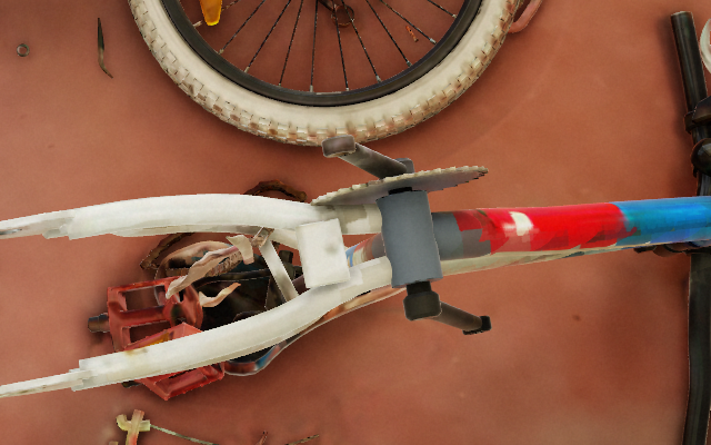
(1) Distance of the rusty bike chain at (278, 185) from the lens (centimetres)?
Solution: 241
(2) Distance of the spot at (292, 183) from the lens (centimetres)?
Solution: 242
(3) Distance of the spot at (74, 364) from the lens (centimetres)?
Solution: 237
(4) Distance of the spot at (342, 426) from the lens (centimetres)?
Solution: 238
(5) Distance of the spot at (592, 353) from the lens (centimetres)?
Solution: 241
